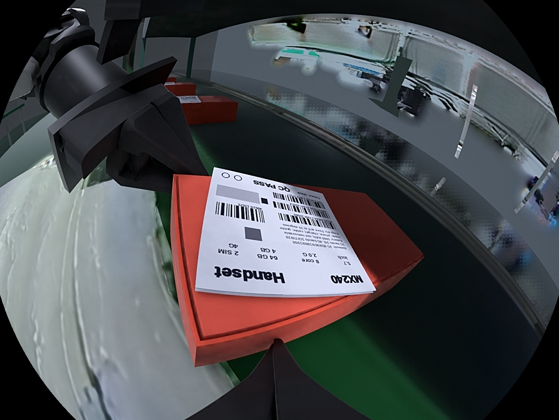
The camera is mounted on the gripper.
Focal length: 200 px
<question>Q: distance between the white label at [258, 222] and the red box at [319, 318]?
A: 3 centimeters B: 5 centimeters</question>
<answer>B</answer>
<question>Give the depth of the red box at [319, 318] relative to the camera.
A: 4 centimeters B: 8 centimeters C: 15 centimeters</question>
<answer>B</answer>
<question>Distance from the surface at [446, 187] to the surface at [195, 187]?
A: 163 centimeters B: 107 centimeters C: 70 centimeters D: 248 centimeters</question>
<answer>C</answer>
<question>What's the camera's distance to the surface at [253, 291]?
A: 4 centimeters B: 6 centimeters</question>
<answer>B</answer>
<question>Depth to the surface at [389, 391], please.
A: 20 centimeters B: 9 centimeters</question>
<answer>B</answer>
